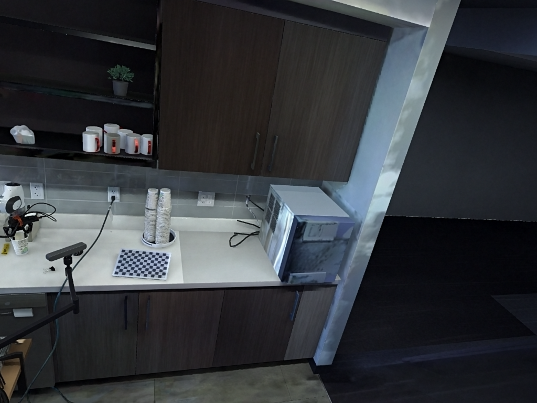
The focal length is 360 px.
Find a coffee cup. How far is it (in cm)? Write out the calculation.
Pixel: (20, 245)
Edge pixels: (17, 231), (26, 253)
Apparent size = √((26 - 17)² + (253 - 231)²) = 24 px
Physical size ≈ 13.4 cm
Distance = focal length × physical size / apparent size = 360 × 13.4 / 24 = 201.0 cm
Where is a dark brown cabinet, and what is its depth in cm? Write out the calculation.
Pixel: (325, 138)
Edge pixels: (310, 179), (335, 31)
Apparent size = √((335 - 310)² + (179 - 31)²) = 150 px
Physical size ≈ 86.5 cm
Distance = focal length × physical size / apparent size = 360 × 86.5 / 150 = 207.6 cm
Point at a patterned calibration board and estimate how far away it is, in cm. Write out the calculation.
Pixel: (126, 262)
Edge pixels: (116, 262), (168, 266)
Apparent size = √((168 - 116)² + (266 - 262)²) = 52 px
Physical size ≈ 30.0 cm
Distance = focal length × physical size / apparent size = 360 × 30.0 / 52 = 207.7 cm
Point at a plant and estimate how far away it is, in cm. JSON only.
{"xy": [124, 68], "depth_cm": 187.4}
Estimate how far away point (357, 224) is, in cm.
228.4
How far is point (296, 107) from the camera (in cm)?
207.9
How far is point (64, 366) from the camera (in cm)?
218.8
